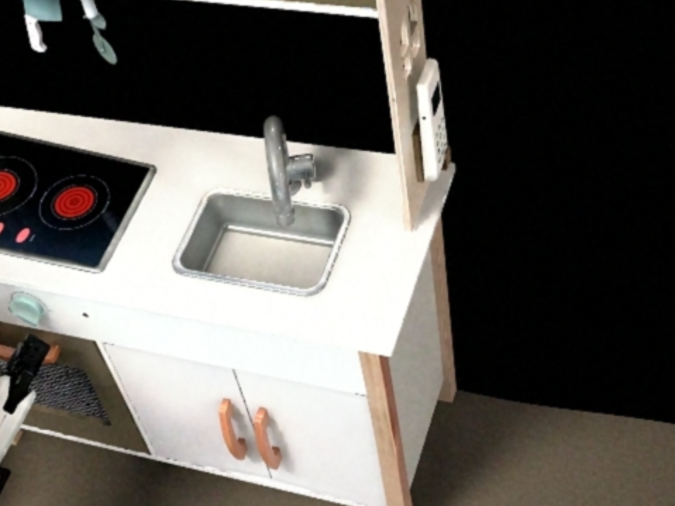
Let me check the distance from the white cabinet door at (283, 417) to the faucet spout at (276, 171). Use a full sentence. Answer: The faucet spout at (276, 171) lies at a distance from the white cabinet door at (283, 417) of about 0.37 m.
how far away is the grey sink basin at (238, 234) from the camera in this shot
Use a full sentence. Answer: The camera depth at the grey sink basin at (238, 234) is 1.50 m.
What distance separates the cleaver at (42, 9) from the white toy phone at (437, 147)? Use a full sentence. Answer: In the real scene, the cleaver at (42, 9) and the white toy phone at (437, 147) are separated by 0.49 m, point to point.
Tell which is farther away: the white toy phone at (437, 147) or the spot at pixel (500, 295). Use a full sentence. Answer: Of the white toy phone at (437, 147) and the spot at pixel (500, 295), the one sitting further away is the spot at pixel (500, 295).
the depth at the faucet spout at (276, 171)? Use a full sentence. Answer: In this image, the depth of the faucet spout at (276, 171) is roughly 1.31 m.
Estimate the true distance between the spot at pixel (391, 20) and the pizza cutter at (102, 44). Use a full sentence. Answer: The direct distance between the spot at pixel (391, 20) and the pizza cutter at (102, 44) works out to 0.41 m.
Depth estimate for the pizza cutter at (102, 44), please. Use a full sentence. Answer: The camera sees the pizza cutter at (102, 44) at a depth of 1.40 m.
